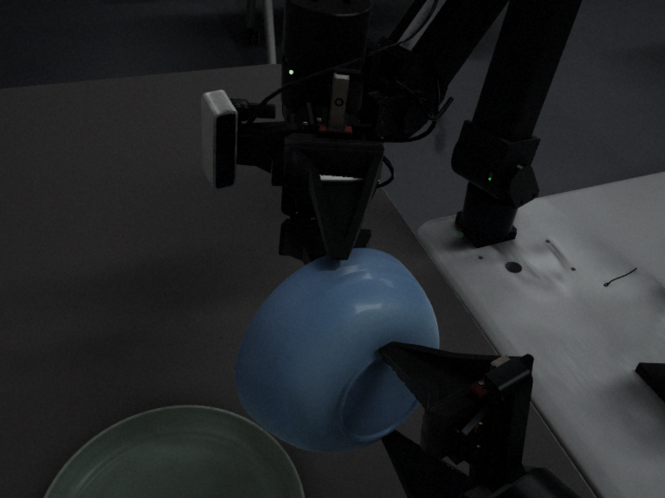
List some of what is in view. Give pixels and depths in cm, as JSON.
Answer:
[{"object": "blue bowl", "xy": [313, 399], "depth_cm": 35.9}]

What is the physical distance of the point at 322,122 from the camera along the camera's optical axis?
45.9 cm

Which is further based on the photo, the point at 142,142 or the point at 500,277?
the point at 142,142

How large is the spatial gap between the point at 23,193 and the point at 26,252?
0.383 ft

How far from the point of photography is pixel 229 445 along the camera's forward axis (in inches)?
22.16

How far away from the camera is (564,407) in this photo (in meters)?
0.621

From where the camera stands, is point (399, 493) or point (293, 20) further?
point (399, 493)

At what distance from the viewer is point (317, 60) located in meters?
0.462

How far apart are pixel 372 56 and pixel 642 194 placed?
1.806ft

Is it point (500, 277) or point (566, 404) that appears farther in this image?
point (500, 277)

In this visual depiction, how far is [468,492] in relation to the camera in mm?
298

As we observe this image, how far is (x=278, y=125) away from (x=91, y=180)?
476 millimetres

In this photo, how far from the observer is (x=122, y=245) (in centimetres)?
75.6

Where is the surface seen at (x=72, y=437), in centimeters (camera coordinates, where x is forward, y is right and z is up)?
(56.7, -22.3, -16.1)

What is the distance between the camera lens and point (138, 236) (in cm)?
77.1

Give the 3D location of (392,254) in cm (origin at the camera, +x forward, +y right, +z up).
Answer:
(77.6, 7.0, -0.7)

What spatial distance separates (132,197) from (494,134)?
44.3 centimetres

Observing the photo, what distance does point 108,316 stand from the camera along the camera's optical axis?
674 millimetres
